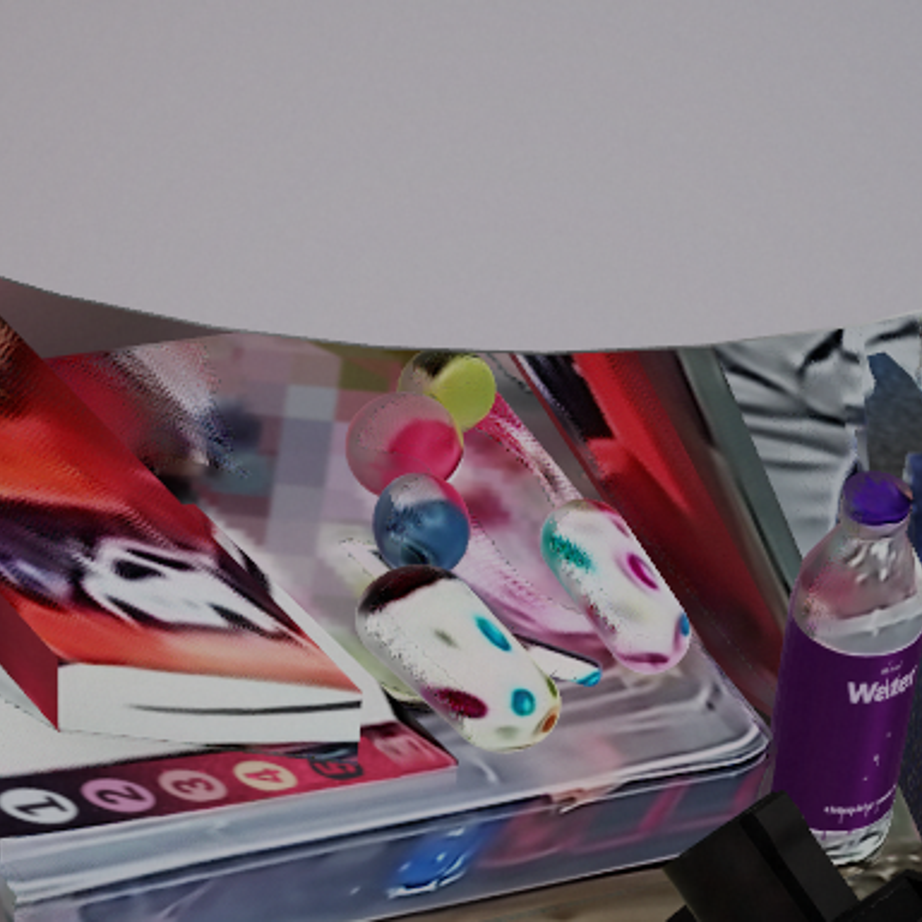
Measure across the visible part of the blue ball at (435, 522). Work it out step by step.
Real span: about 4.6 cm
Edges: (372, 522), (470, 522)
Span in the image = 470 - 372 = 98 px
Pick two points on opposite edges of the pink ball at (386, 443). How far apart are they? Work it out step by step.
Real span: about 5.6 cm
Edges: (346, 452), (460, 429)
Span in the image = sqrt((460 - 346)^2 + (452 - 429)^2) = 116 px
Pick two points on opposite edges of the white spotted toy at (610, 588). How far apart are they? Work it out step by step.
Real span: about 4.0 cm
Edges: (580, 609), (651, 562)
Span in the image = sqrt((651 - 580)^2 + (609 - 562)^2) = 85 px
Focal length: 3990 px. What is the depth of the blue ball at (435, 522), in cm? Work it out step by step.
Distance from the camera = focal length * real span / span in the image = 3990 * 4.6 / 98 = 187.3 cm
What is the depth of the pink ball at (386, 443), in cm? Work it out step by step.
Distance from the camera = focal length * real span / span in the image = 3990 * 5.6 / 116 = 192.6 cm
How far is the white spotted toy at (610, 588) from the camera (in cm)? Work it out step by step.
Distance from the camera = focal length * real span / span in the image = 3990 * 4.0 / 85 = 187.8 cm
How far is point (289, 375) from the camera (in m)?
1.991
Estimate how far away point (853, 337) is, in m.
3.260
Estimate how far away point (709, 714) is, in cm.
182.8
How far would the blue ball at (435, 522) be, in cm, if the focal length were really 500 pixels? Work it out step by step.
Distance from the camera = focal length * real span / span in the image = 500 * 4.6 / 98 = 23.5 cm
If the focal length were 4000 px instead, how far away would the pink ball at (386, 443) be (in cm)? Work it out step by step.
Distance from the camera = focal length * real span / span in the image = 4000 * 5.6 / 116 = 193.1 cm
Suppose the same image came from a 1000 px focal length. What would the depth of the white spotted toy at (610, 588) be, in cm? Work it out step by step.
Distance from the camera = focal length * real span / span in the image = 1000 * 4.0 / 85 = 47.1 cm
